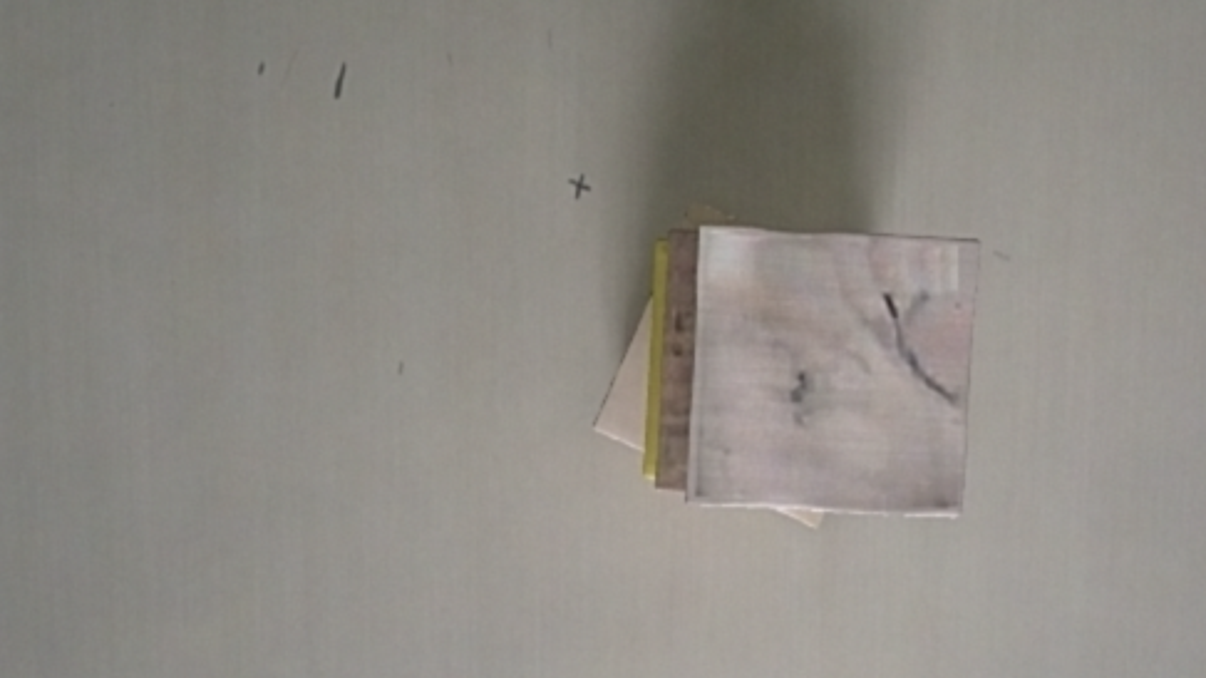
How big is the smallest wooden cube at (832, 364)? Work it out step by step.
Actual size ≈ 4.0 cm
Edges: (825, 511), (840, 231)
Apparent size = √((840 - 825)² + (511 - 231)²) = 280 px
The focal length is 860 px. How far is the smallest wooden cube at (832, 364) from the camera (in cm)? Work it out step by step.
Depth = focal length · actual size / apparent size = 860 · 4.0 / 280 = 12.3 cm
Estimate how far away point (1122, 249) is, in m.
0.36
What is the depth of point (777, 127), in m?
0.35
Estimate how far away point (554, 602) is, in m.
0.36
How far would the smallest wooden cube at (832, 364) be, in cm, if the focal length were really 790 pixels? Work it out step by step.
Depth = focal length · actual size / apparent size = 790 · 4.0 / 280 = 11.3 cm
